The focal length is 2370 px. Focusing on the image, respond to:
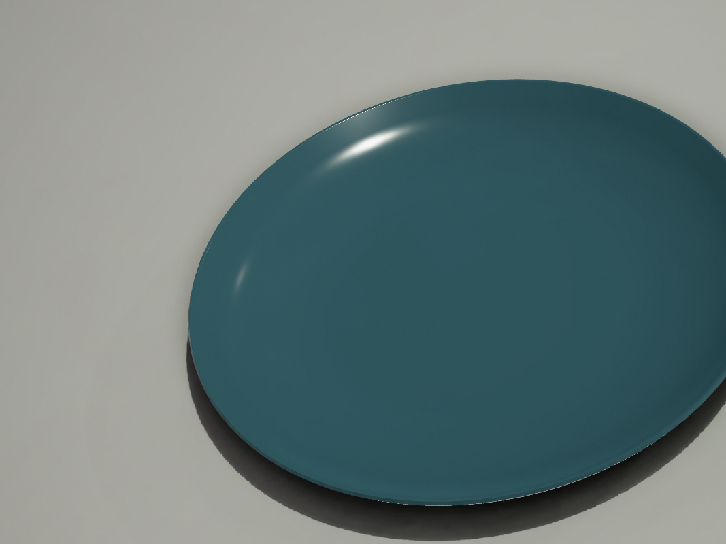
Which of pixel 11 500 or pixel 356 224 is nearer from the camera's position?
pixel 11 500

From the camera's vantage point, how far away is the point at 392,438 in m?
0.39

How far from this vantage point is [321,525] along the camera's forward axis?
382 millimetres

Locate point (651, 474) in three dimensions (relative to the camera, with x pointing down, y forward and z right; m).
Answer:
(0.032, 0.377, 0.046)

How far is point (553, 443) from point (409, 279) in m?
0.05

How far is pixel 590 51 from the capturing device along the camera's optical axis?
451mm

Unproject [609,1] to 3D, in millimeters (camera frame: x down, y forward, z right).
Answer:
(-52, 460, 48)

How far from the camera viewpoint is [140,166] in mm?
451

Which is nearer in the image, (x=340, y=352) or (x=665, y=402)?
(x=665, y=402)

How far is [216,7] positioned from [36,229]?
0.07 m

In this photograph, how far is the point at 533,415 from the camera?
15.24 inches

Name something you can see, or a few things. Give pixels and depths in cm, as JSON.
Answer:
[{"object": "blue plate", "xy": [571, 268], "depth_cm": 40.9}]

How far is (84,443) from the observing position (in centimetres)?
40.4

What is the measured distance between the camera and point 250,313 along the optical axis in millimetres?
412

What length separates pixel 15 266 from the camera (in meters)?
0.44

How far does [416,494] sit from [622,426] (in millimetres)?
35

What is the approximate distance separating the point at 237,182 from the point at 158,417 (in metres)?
0.06
